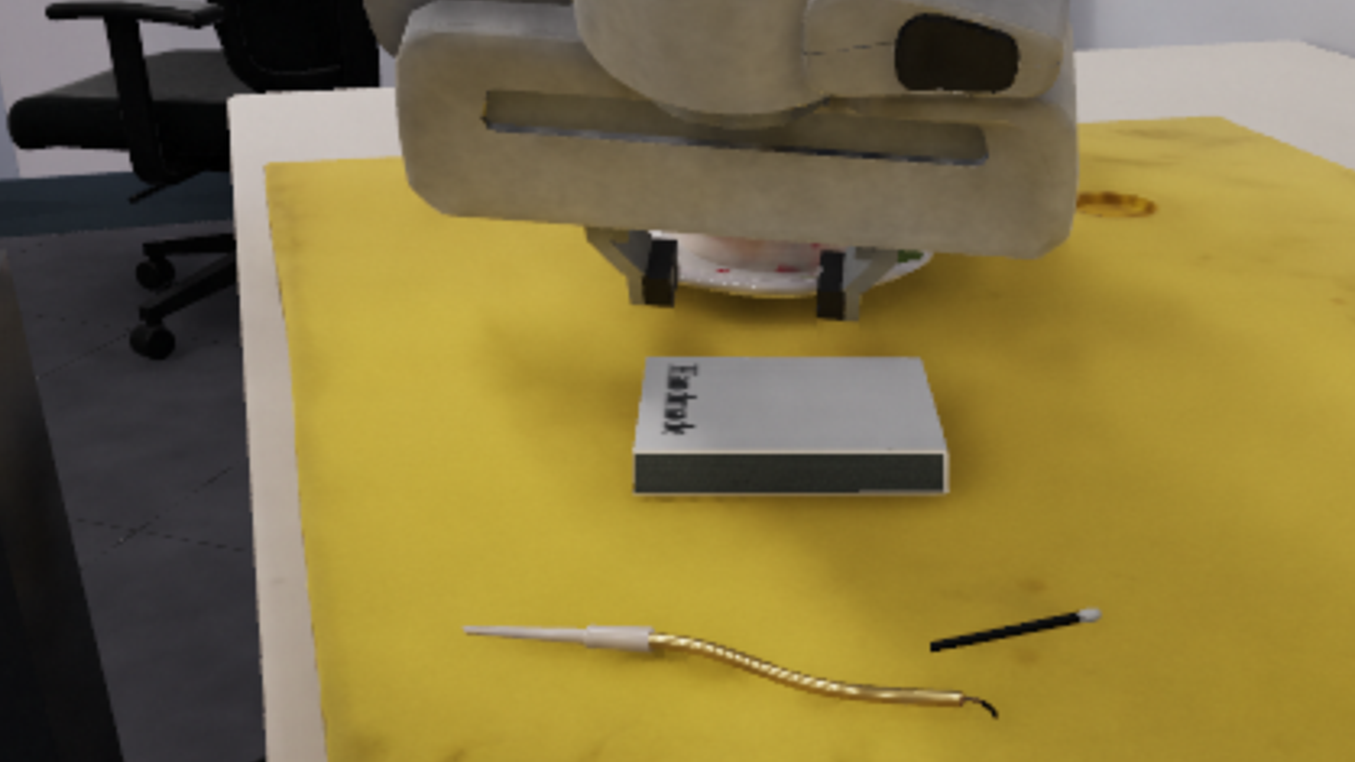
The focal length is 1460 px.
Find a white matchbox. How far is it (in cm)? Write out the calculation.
Position in the image: (727, 436)
Endpoints: (638, 424), (939, 424)
Span in the image = 939 − 638 = 301 px
True span ≈ 8.4 cm
Depth = focal length × true span ÷ span in the image = 1460 × 8.4 ÷ 301 = 40.7 cm
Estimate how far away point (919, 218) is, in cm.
43.3
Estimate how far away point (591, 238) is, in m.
0.46
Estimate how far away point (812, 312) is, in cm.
51.9
